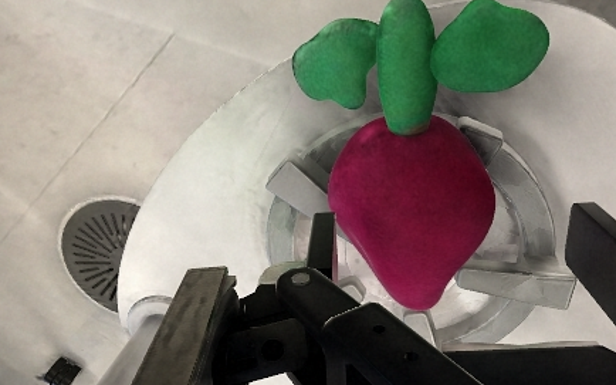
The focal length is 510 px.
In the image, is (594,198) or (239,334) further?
(594,198)

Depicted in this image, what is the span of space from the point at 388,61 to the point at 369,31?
1.5 cm

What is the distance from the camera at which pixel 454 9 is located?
194mm

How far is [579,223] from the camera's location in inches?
5.88

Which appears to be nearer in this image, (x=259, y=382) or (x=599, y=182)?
(x=599, y=182)

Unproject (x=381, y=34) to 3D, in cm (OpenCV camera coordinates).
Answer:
(2.4, -5.2, 16.8)

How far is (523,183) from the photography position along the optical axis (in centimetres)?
20.5

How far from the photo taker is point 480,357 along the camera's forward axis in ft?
0.307

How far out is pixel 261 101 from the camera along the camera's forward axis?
0.735ft

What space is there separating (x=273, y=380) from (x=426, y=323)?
0.362 ft

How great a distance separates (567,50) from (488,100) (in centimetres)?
3.4

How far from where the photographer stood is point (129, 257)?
10.80 inches

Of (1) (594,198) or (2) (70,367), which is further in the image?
(2) (70,367)

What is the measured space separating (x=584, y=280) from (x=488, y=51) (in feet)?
0.245

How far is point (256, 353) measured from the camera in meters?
0.115

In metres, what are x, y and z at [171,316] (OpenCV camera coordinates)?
(-0.027, 0.024, 0.101)

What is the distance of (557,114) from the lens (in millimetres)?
203
